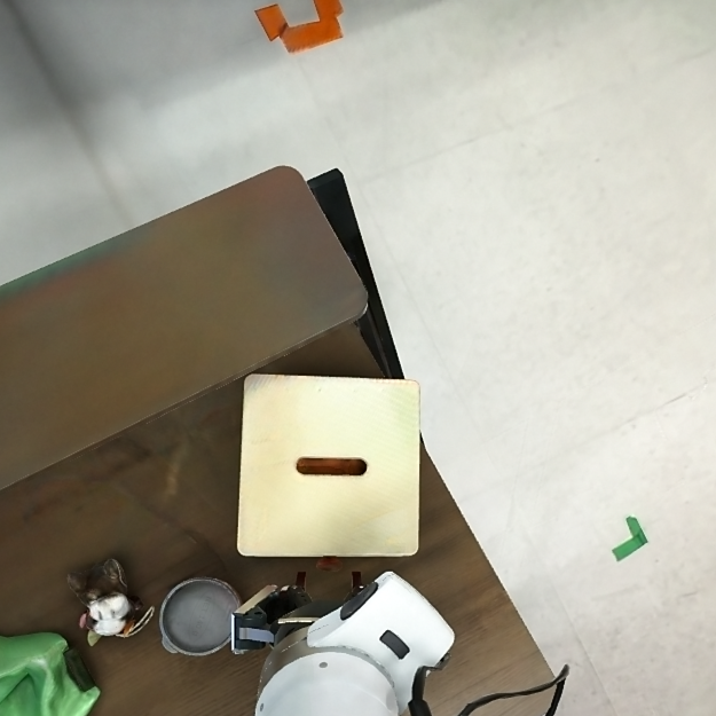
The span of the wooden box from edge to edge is 147 mm.
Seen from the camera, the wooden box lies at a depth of 765 mm.
